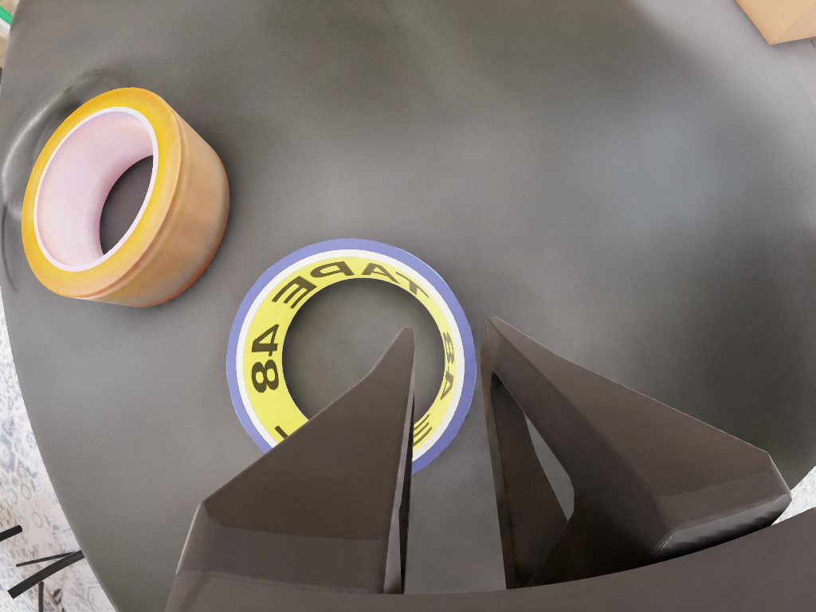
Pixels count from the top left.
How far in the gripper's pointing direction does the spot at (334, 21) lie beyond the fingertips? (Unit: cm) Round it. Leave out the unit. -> 18
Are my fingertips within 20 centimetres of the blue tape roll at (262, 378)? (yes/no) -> yes
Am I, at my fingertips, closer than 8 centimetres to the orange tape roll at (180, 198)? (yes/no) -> no
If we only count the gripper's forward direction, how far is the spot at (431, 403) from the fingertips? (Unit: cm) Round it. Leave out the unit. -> 5
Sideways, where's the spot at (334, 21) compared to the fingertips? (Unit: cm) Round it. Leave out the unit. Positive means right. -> -5
